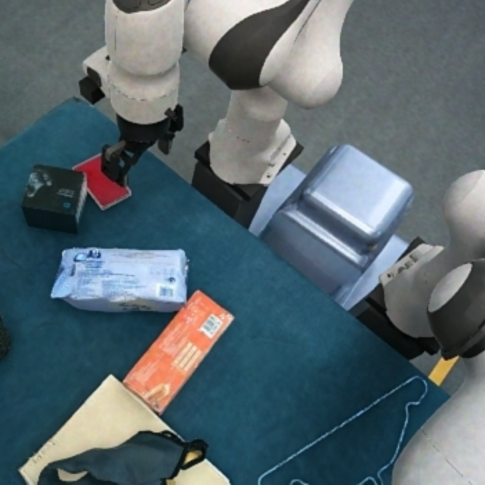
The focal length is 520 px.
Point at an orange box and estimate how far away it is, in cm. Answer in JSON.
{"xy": [154, 387], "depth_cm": 92.2}
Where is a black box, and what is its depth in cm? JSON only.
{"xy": [58, 199], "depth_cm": 102.9}
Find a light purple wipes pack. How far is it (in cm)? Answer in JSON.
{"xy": [129, 290], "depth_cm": 94.6}
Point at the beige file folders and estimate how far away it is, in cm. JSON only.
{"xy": [113, 412], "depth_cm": 93.4}
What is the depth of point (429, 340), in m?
1.059
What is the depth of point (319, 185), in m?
1.191
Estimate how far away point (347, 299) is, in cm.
158.5
